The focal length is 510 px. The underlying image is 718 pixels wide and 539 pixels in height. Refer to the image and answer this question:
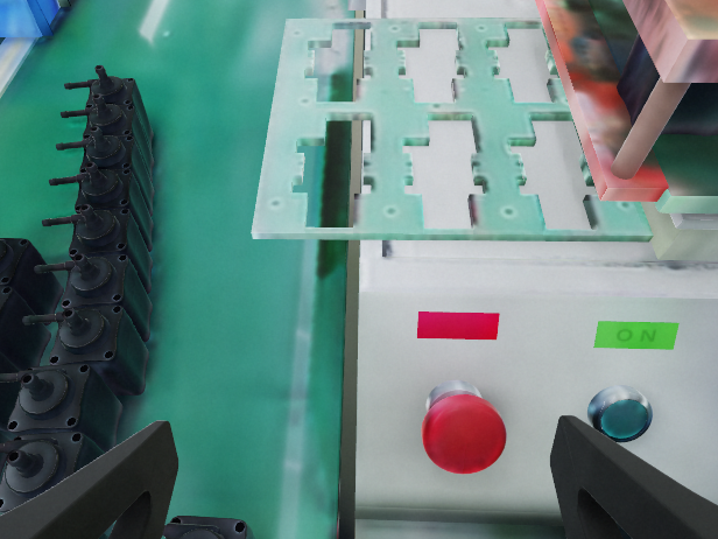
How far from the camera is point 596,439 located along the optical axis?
0.312 feet

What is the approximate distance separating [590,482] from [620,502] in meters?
0.010

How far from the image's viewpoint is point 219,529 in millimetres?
262

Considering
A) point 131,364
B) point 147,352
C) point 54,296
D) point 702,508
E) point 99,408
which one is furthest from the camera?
point 54,296

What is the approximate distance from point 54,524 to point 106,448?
30.7cm

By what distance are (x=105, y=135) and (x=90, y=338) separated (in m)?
0.198

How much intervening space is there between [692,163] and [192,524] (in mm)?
293

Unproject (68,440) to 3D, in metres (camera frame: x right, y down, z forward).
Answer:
(-0.169, 0.100, 0.291)

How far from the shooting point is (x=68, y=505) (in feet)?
0.246

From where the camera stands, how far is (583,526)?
96 mm

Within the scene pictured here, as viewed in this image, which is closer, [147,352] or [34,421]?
[34,421]

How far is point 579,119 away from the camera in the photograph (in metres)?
0.246

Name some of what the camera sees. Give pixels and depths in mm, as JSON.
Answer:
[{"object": "green cover plate", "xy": [373, 98], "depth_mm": 325}]

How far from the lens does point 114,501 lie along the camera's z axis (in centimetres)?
8.7

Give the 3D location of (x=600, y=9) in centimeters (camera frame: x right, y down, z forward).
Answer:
(13.4, -14.3, 29.6)

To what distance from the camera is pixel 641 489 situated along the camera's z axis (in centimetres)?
7.7

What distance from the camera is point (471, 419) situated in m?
0.229
